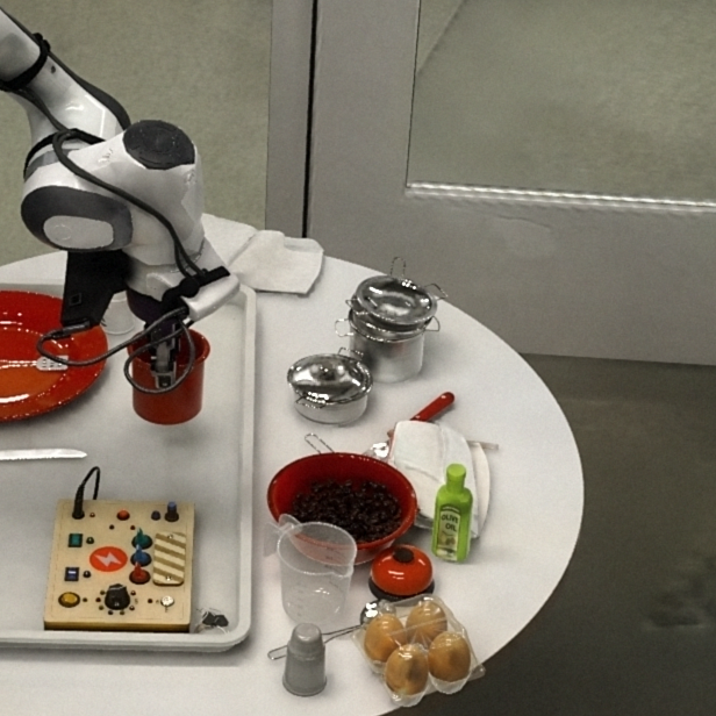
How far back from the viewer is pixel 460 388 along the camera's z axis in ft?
8.717

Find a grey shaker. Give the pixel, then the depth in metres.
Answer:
(312, 680), 2.216 metres

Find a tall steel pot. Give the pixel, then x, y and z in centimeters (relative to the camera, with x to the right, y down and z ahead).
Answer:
(392, 370), at (4.1, 1.5, 264.2)

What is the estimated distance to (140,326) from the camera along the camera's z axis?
2.715 metres

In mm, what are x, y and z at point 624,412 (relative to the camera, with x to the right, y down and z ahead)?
(466, 94, 3854)

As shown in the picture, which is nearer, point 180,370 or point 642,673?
point 180,370

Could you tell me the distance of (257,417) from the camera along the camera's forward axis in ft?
8.500

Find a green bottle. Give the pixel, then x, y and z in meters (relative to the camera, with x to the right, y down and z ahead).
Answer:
[456, 530], at (0.105, 0.185, 2.372)

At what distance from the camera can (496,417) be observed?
2614mm

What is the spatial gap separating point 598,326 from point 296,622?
5.614ft

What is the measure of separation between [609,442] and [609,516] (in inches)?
7.80

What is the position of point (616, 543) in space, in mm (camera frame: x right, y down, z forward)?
(418, 300, 3570)

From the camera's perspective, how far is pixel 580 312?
3.902 metres

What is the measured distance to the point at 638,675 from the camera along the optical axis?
130.95 inches

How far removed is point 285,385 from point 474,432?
0.779 ft

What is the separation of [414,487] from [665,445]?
4.627ft

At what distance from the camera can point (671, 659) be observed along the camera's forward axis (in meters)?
3.358

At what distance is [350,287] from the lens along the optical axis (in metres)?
2.819

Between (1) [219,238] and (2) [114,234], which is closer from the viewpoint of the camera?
(2) [114,234]

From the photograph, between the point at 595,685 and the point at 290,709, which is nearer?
the point at 290,709
